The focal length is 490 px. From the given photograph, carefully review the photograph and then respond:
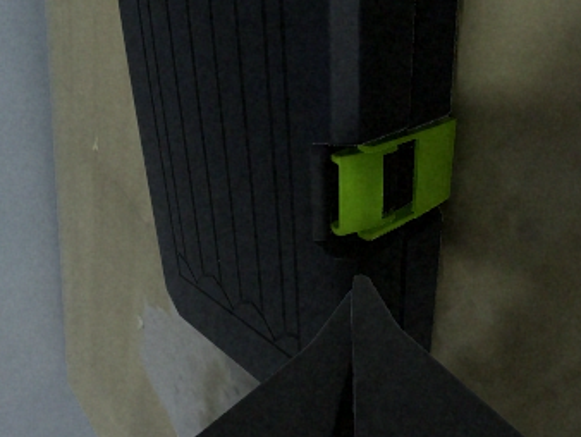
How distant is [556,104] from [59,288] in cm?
89.8

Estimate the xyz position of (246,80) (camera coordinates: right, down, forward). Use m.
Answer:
(-0.015, -0.050, 0.174)

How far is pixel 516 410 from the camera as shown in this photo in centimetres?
22.0

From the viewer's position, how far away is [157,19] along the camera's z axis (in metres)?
0.20

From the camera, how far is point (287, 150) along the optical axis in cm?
17.1

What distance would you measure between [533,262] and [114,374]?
677 millimetres

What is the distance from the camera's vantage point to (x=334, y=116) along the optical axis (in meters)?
0.15

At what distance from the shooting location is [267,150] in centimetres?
18.0

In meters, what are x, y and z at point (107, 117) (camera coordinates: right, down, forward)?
(-0.159, -0.094, 0.466)

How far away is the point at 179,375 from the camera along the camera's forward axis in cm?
55.0

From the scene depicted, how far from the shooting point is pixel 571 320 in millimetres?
181

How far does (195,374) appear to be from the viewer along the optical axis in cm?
51.4

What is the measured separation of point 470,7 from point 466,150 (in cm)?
5.6

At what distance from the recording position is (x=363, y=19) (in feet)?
0.43

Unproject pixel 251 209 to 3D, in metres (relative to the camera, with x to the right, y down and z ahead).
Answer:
(-0.014, -0.005, 0.203)
